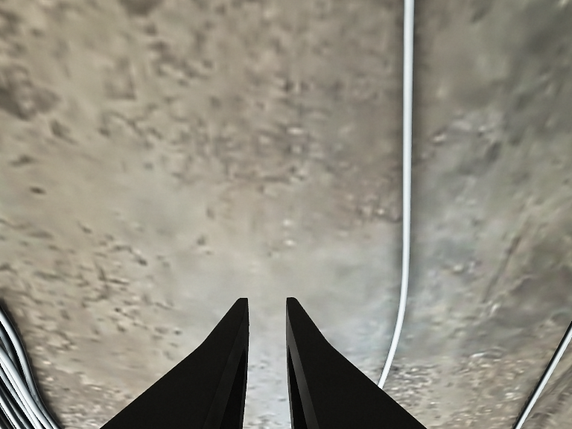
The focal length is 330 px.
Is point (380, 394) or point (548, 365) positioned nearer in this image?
point (380, 394)

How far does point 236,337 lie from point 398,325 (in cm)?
12.7

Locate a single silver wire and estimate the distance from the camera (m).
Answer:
[406,246], 0.153 m

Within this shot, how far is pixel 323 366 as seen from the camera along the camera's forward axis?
0.07m

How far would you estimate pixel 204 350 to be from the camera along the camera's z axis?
0.237 feet

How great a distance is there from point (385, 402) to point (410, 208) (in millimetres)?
101

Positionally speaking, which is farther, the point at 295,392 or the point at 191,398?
the point at 295,392

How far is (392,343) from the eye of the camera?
18.8 cm

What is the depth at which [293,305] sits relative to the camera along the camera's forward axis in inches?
3.93

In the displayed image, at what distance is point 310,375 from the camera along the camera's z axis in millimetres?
63

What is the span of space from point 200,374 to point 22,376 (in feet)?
0.69

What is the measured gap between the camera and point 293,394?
0.09m

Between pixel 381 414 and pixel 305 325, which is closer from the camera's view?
pixel 381 414

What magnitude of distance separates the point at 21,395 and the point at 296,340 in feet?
0.72

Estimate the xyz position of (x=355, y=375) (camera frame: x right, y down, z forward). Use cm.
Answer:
(1.3, 3.0, 6.2)

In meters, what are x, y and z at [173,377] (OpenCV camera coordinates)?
(-0.021, 0.030, 0.062)

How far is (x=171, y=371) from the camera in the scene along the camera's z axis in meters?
0.06

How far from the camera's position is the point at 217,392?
0.06 m
